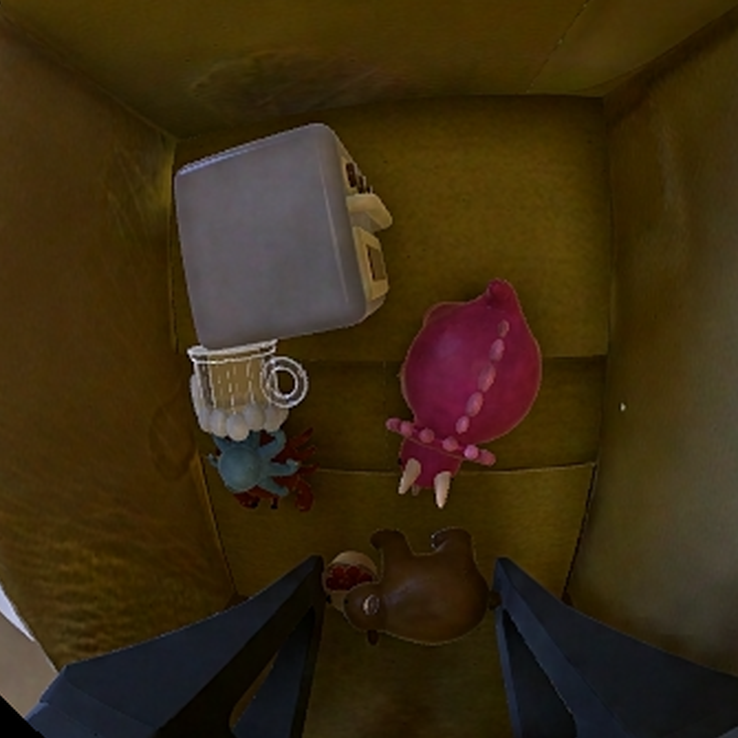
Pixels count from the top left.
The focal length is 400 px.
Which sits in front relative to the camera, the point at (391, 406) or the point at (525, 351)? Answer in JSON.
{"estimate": "point at (525, 351)"}

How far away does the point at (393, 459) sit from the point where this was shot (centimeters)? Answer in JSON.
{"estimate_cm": 12.5}

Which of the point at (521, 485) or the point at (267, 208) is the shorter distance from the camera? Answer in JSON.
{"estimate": "point at (267, 208)"}

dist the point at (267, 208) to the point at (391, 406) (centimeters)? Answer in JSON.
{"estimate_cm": 7.1}

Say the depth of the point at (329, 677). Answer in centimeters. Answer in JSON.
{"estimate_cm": 11.0}

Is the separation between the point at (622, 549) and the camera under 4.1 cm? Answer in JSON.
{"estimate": false}

